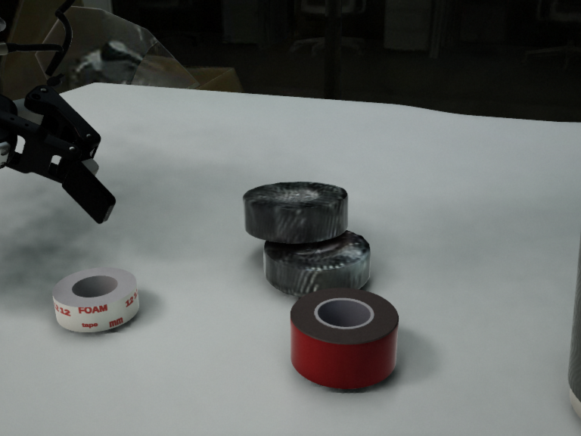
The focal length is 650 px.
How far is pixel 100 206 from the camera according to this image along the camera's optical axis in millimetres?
398

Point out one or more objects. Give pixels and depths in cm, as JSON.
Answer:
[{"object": "white tape roll", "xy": [82, 309], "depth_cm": 34.1}]

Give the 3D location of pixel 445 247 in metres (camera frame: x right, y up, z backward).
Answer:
(0.107, -0.021, -0.447)

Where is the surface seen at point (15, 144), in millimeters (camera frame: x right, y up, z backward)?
(-169, 45, -393)

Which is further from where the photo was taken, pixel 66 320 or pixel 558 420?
pixel 66 320

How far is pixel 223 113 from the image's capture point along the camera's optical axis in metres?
0.80

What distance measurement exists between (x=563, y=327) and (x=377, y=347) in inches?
4.88

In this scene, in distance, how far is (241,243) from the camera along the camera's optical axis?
45.4 centimetres

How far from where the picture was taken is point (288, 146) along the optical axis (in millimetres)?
668

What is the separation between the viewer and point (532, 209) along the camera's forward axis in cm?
51.0

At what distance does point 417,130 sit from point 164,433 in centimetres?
52.1

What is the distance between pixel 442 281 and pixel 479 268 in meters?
0.03

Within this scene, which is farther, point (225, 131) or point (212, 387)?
point (225, 131)

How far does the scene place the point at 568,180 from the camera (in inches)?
22.48

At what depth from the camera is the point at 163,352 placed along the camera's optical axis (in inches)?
13.12

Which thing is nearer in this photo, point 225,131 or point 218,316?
point 218,316

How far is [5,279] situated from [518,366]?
307mm

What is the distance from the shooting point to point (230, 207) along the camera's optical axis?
0.52 m
